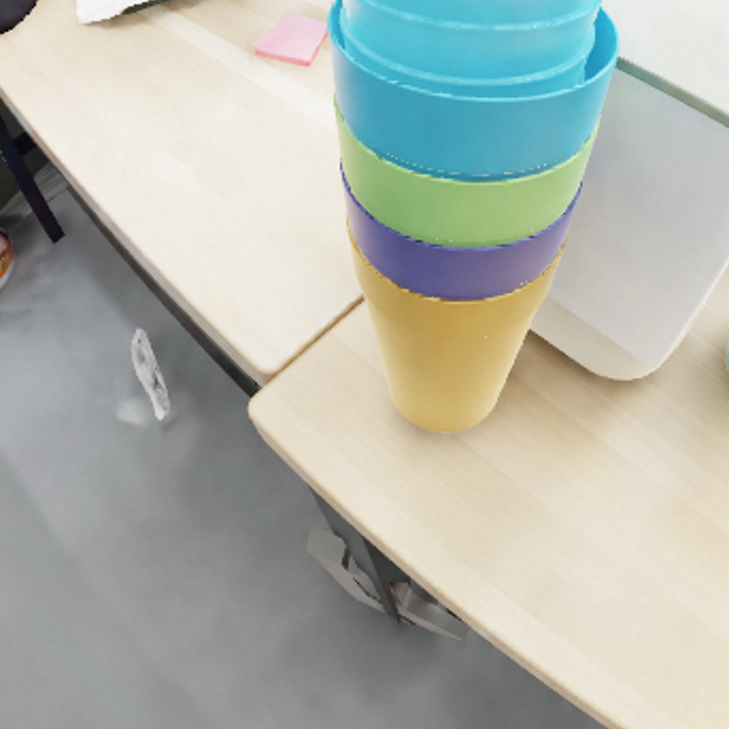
Input: What's the range from the camera to the point at (434, 727)? Give it in inches. A rough figure will do.
Output: around 44 inches
Input: How far from the camera would you say the point at (241, 710) is? Give it in inches. A rough figure will do.
Output: around 45 inches
Input: Distance from camera to the point at (113, 258) minus distance to the point at (628, 324): what is it? Give it in inches. A rough figure will do.
Output: around 59 inches
Input: 20 inches — is the point at (443, 655) closer than that to the camera? Return a boolean.
Output: false
Input: Tell me how far into the scene the point at (400, 194) sits, measured from the camera. Give it in inches. A rough figure will do.
Output: around 7 inches
